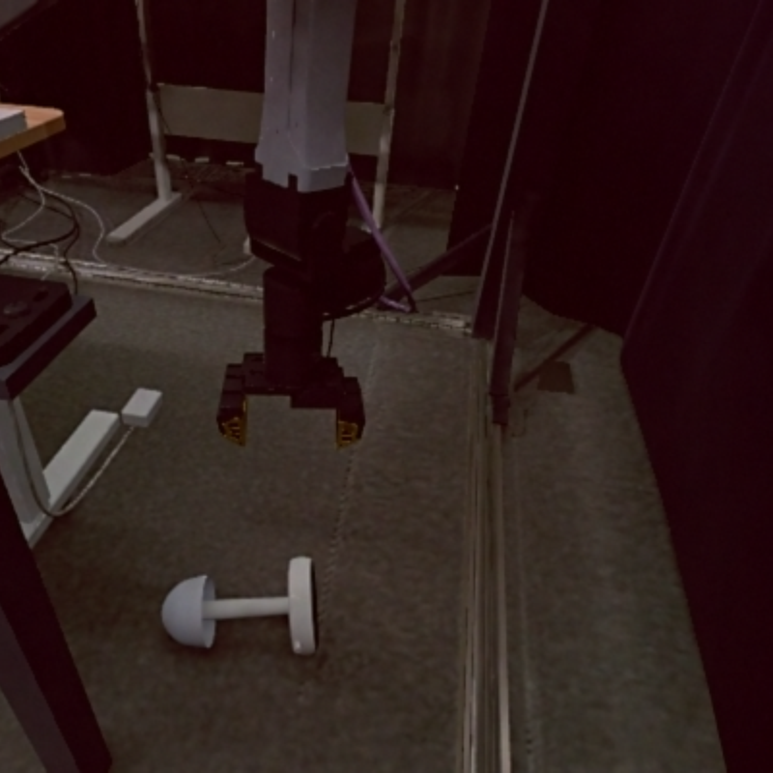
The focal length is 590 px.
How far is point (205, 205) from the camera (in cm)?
209.8
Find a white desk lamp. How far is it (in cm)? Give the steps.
Position in the image: (184, 625)
Opposite edges: (162, 605), (316, 605)
Size in pixels = 316 - 162 = 154 px
Real size ≈ 20.2 cm
Depth = focal length × real size / size in pixels = 590 × 20.2 / 154 = 77.4 cm
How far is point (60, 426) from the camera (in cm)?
113.1
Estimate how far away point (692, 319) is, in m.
1.041
